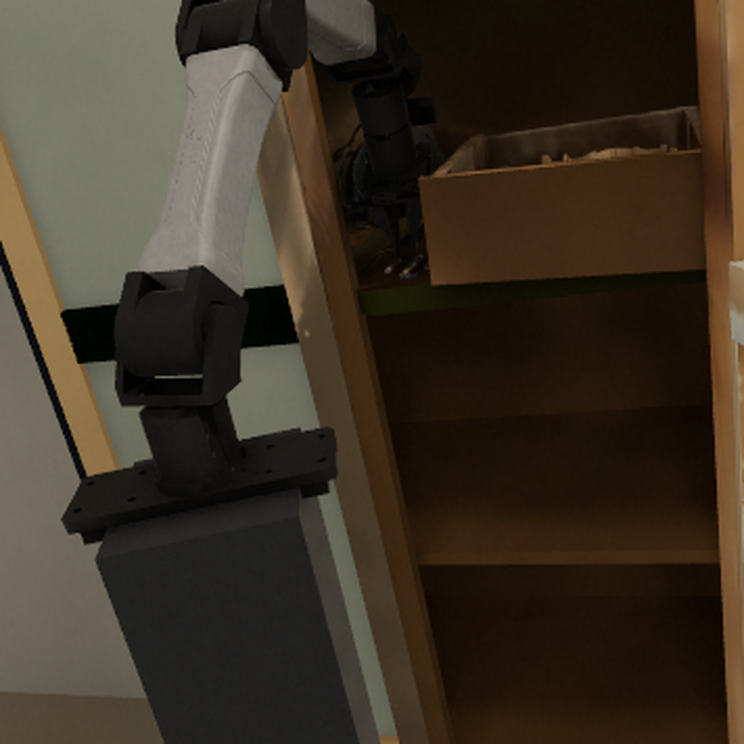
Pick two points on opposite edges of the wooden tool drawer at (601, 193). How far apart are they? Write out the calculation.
Physical span ≈ 28.6 cm
Endpoints: (422, 204), (701, 187)
Span in pixels = sqrt((701 - 422)^2 + (204 - 187)^2) = 280 px
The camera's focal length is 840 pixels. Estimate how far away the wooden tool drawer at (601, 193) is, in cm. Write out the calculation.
Depth = focal length * physical span / span in pixels = 840 * 28.6 / 280 = 85.8 cm
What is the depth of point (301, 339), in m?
1.05
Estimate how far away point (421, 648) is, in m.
1.22
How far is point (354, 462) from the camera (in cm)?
110.9
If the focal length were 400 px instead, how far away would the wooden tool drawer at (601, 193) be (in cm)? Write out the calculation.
Depth = focal length * physical span / span in pixels = 400 * 28.6 / 280 = 40.9 cm
